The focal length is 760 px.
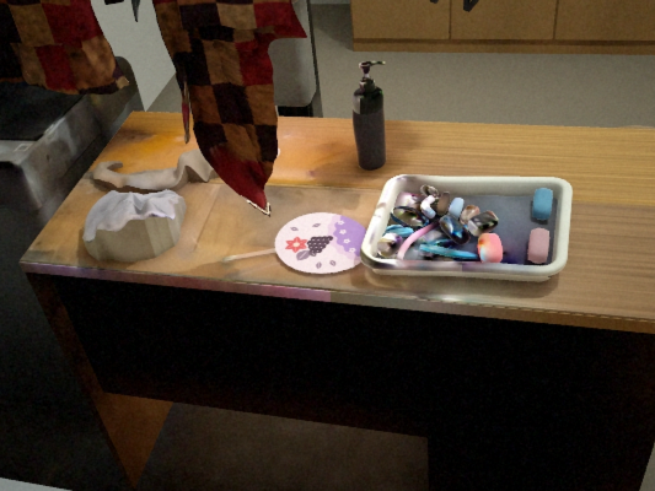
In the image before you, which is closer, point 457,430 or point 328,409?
point 457,430

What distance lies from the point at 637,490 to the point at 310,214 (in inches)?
32.86

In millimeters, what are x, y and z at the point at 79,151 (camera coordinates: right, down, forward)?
(-590, -223, 1784)

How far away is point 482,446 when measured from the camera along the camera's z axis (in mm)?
1513

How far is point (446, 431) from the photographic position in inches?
59.36

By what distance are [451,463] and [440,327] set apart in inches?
16.10

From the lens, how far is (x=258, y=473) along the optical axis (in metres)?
1.97

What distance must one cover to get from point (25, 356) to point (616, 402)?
1490 mm

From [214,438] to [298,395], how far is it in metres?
0.56

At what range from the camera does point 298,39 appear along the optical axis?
1.79 metres

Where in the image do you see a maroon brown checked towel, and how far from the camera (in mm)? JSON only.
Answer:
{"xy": [231, 131], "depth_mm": 1240}

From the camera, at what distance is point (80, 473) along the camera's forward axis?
2016 mm

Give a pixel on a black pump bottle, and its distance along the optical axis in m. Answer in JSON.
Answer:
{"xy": [374, 124], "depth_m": 1.494}

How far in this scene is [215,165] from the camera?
1263 mm

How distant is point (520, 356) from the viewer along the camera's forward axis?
1.32m

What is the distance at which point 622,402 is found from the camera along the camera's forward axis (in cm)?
133.7

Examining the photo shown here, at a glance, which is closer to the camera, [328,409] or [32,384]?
[328,409]

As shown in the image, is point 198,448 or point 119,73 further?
point 198,448

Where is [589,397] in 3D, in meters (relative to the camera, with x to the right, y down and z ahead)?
(0.461, 0.268, 1.348)
